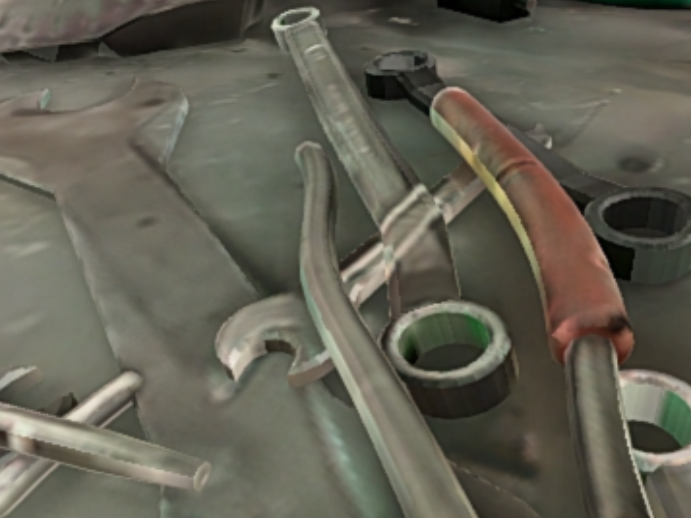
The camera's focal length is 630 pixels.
The long ring spanner at <419, 306> — depth, in centimeters?
=> 10.9 cm
ok so the spot at pixel <424, 466> and the spot at pixel <204, 310>, which one is further away from the camera in this shot
=> the spot at pixel <204, 310>
What is the depth value of the spot at pixel <513, 8>, in centimeters?
=> 27.3 cm
Who's closer to the camera, the spot at pixel <97, 227> or the spot at pixel <600, 306>?
=> the spot at pixel <600, 306>
